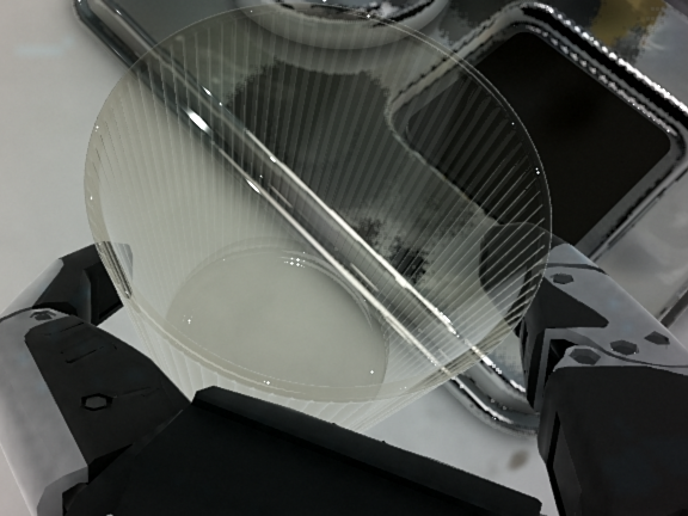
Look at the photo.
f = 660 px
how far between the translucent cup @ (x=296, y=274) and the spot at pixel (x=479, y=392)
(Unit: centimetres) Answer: About 8.7 cm.
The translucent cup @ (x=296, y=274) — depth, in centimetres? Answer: About 21.7 cm.
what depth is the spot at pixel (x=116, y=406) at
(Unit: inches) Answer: About 3.4 in.
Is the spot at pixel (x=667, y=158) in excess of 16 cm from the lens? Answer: Yes.
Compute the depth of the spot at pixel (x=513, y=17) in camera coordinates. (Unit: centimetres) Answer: About 31.8 cm.
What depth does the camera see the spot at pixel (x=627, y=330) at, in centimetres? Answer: About 11.8 cm.
